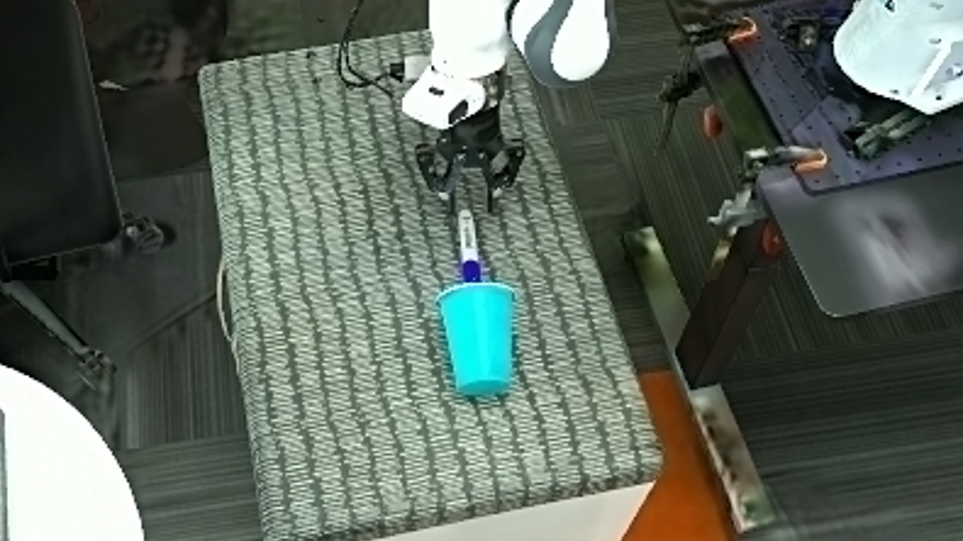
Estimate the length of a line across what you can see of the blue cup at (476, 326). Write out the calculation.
Physical span ≈ 13.3 cm
Edges: (476, 282), (476, 394)
Span in the image = 394 − 282 = 112 px
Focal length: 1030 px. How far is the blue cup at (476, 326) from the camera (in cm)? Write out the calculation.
Depth = focal length × physical span ÷ span in the image = 1030 × 13.3 ÷ 112 = 122.3 cm
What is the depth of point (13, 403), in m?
1.09
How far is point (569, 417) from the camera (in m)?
1.23
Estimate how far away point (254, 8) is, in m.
2.41
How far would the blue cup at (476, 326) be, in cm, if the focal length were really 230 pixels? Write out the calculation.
Depth = focal length × physical span ÷ span in the image = 230 × 13.3 ÷ 112 = 27.3 cm
